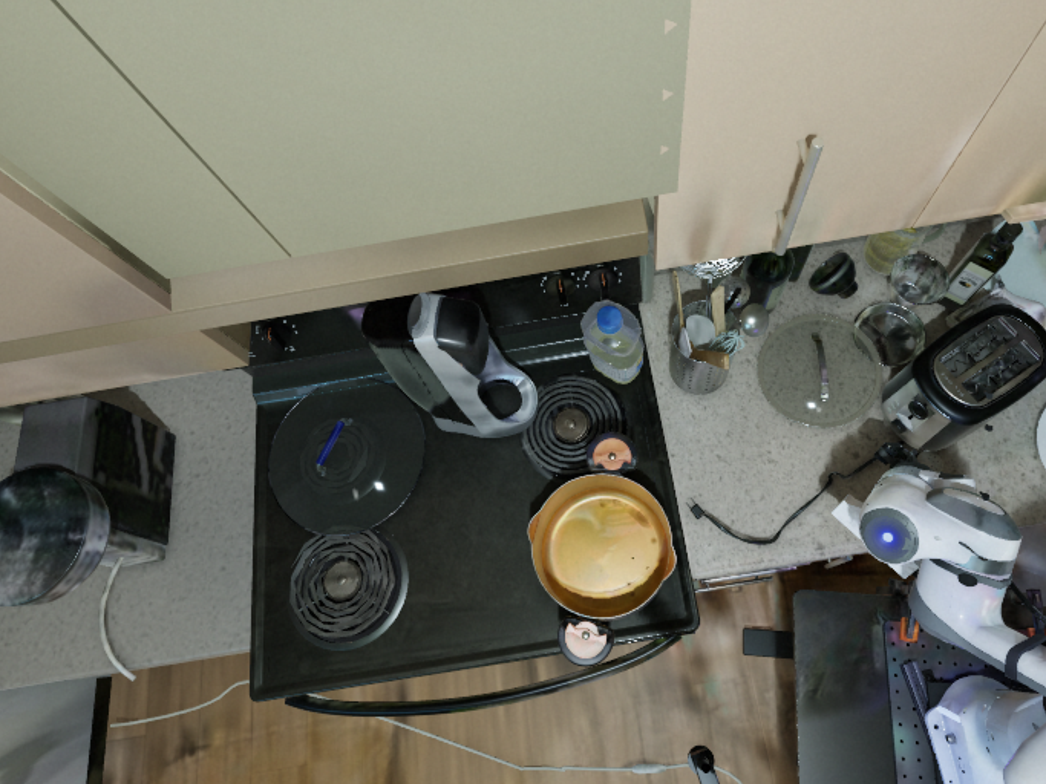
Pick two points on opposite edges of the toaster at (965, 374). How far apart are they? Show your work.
Physical size ≈ 15.4 cm
Edge pixels: (939, 337), (995, 416)
Apparent size = sqrt((995 - 939)^2 + (416 - 337)^2) = 97 px
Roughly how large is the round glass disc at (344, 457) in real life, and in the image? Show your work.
Physical size ≈ 30.2 cm
Edge pixels: (268, 457), (425, 457)
Apparent size = 425 - 268 = 157 px
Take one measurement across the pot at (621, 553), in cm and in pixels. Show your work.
Physical size ≈ 25.0 cm
Edge pixels: (542, 505), (655, 593)
Apparent size = sqrt((655 - 542)^2 + (593 - 505)^2) = 143 px
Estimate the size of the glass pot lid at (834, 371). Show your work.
Physical size ≈ 23.1 cm
Edge pixels: (756, 371), (881, 371)
Apparent size = 881 - 756 = 125 px
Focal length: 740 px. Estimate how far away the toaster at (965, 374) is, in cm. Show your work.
Depth = focal length * physical size / apparent size = 740 * 15.4 / 97 = 117.5 cm
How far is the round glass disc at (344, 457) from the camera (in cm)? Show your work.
Depth = focal length * physical size / apparent size = 740 * 30.2 / 157 = 142.3 cm
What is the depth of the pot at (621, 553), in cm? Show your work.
Depth = focal length * physical size / apparent size = 740 * 25.0 / 143 = 129.4 cm
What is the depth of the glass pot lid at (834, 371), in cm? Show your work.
Depth = focal length * physical size / apparent size = 740 * 23.1 / 125 = 136.8 cm
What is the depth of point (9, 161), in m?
0.570
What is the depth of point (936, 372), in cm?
122.7
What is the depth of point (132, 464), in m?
1.353
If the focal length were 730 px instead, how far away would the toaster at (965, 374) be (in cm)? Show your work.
Depth = focal length * physical size / apparent size = 730 * 15.4 / 97 = 115.9 cm
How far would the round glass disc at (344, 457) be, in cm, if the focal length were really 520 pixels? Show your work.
Depth = focal length * physical size / apparent size = 520 * 30.2 / 157 = 100.0 cm
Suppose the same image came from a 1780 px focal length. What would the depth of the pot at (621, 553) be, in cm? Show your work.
Depth = focal length * physical size / apparent size = 1780 * 25.0 / 143 = 311.2 cm
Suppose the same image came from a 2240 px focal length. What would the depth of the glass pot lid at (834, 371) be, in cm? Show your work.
Depth = focal length * physical size / apparent size = 2240 * 23.1 / 125 = 414.0 cm
